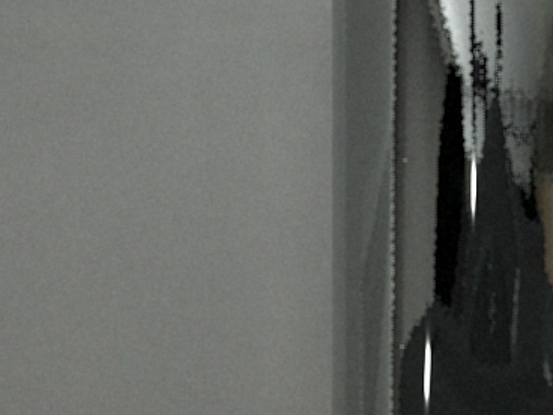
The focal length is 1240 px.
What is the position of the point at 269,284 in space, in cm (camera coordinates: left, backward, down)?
(0.1, -12.7, 0.8)

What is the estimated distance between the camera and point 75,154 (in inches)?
4.75

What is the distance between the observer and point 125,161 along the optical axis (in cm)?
12.2

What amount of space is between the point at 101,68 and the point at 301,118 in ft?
0.068

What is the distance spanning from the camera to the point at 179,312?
12.5 centimetres

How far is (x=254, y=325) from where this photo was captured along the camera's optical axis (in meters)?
0.127

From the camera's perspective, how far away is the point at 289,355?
12.8 cm

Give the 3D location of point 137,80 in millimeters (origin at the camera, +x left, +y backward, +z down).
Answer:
(14, -121, -12)

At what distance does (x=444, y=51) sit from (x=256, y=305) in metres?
0.068

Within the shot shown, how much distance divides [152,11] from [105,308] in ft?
0.097

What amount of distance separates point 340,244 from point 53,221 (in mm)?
58

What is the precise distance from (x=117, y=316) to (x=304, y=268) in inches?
0.76

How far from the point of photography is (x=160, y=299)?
12.4cm

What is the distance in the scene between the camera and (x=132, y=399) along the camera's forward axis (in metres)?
0.124

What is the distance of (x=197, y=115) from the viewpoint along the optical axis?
0.123 meters

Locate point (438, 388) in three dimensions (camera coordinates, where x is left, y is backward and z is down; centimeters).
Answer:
(-0.8, -6.3, 0.9)

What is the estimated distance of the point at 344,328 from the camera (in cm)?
6.8
